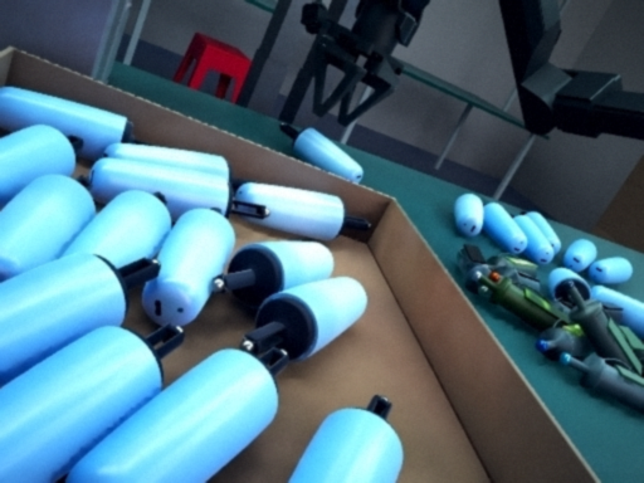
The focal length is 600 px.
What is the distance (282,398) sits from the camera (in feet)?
1.032

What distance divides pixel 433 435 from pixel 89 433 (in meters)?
0.205

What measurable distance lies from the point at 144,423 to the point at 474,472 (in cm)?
20.0

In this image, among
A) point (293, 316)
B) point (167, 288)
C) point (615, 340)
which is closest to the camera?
point (167, 288)

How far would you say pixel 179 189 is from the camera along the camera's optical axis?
0.418 meters

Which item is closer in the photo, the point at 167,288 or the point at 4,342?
the point at 4,342

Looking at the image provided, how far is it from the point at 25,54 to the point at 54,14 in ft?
0.144

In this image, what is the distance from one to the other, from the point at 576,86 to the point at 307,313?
99.3 centimetres

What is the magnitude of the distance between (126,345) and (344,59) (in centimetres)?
52.0

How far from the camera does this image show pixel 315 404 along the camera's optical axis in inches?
12.69

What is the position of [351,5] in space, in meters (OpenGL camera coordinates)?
(0.052, 0.417, -1.064)

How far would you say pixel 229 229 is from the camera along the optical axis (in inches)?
15.08

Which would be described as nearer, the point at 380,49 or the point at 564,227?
the point at 380,49

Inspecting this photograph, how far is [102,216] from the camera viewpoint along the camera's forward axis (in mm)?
328

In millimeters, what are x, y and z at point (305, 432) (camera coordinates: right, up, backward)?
(-8, -95, -299)

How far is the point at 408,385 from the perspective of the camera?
38.2 cm

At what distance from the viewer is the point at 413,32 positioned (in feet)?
2.394

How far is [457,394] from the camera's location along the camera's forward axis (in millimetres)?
384

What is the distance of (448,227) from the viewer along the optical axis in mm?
794

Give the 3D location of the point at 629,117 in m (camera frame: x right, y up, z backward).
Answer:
(0.527, 0.212, -1.031)

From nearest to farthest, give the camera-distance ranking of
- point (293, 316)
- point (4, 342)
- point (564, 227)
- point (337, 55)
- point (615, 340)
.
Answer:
point (4, 342) → point (293, 316) → point (615, 340) → point (337, 55) → point (564, 227)

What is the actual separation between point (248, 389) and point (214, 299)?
131 millimetres

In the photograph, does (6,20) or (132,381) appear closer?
(132,381)
